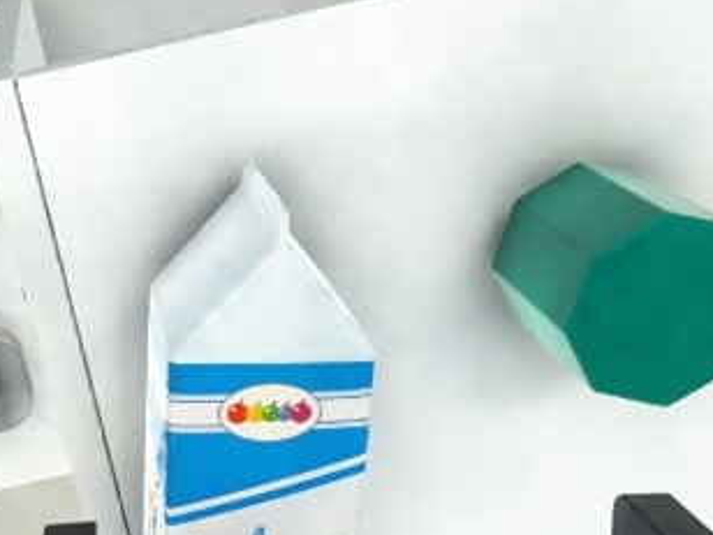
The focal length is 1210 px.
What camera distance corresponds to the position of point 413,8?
0.823 feet

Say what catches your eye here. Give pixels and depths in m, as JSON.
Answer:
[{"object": "green octagonal block", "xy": [635, 292], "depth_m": 0.238}]

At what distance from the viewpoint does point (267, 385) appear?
223 millimetres

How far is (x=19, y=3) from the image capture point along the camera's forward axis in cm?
35.3

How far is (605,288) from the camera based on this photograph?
9.29 inches

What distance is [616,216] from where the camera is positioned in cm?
24.2

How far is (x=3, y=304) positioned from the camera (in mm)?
634

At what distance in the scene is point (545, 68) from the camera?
0.860 ft

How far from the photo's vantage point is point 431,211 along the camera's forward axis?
26.6cm

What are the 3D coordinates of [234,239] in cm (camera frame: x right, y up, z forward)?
(-2.4, 0.5, 23.3)
